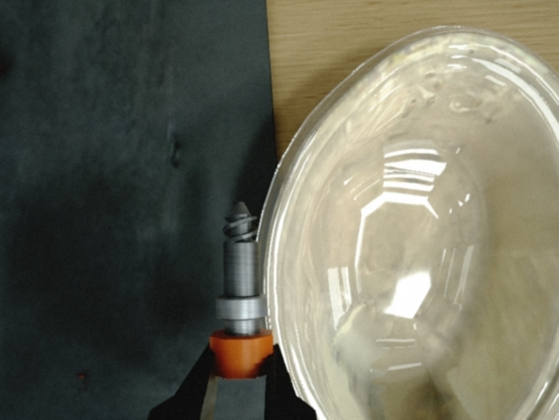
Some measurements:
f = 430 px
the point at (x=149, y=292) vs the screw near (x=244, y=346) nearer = The screw near (x=244, y=346)
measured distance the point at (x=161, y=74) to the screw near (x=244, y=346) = 19 cm
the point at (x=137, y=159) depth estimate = 26 cm
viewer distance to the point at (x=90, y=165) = 26 cm
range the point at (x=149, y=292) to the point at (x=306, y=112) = 15 cm
